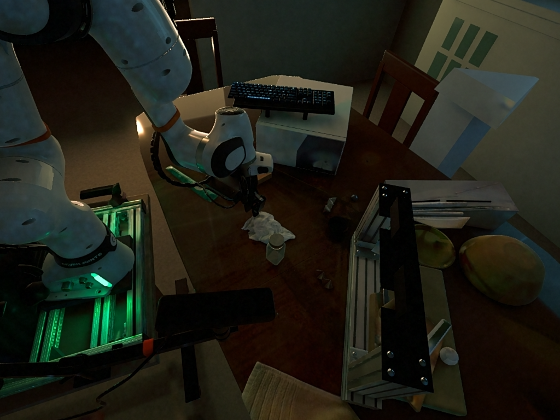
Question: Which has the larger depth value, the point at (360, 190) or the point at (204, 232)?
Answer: point at (360, 190)

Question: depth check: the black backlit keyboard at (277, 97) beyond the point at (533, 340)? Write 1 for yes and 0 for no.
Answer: 1

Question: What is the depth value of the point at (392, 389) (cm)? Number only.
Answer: 45.6

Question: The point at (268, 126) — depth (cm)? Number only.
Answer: 96.0

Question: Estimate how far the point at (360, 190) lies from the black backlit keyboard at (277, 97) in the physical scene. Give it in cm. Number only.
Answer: 46.6

